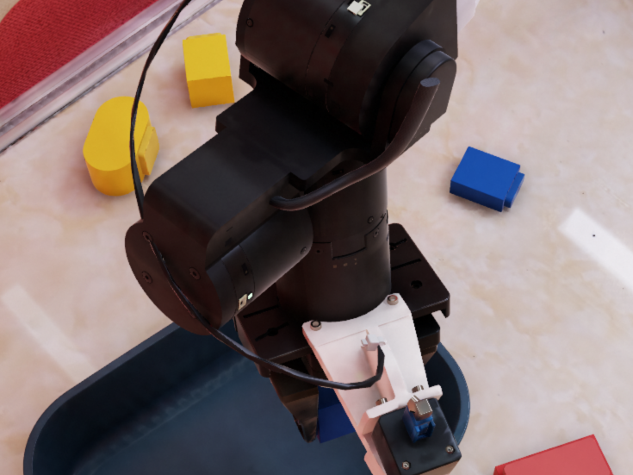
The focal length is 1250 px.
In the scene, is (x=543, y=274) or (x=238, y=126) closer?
(x=238, y=126)

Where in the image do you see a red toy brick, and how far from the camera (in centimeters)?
(579,465), 73.8 centimeters

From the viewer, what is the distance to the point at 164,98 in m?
0.920

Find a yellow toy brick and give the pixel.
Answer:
(197, 53)

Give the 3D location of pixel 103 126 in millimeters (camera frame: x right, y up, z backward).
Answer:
(-148, 78, -869)

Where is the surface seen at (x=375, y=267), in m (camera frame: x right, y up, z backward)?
(0.028, -0.014, -0.589)

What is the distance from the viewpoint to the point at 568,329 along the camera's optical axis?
2.665ft

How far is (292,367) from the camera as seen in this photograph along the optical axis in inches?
24.57

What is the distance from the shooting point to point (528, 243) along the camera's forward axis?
0.847 meters

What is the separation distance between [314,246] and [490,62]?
0.406 m

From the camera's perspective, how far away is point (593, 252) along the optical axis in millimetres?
842

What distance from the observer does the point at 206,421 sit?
783 millimetres

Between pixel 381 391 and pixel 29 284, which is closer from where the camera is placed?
pixel 381 391

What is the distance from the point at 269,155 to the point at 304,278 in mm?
92

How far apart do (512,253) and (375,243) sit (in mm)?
284

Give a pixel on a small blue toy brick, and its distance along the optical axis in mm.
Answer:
(484, 175), 857 mm

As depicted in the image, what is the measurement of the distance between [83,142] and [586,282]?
36.9 centimetres

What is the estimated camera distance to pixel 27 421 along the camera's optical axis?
790mm

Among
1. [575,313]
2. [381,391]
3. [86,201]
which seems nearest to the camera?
[381,391]

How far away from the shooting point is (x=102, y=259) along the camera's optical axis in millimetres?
851
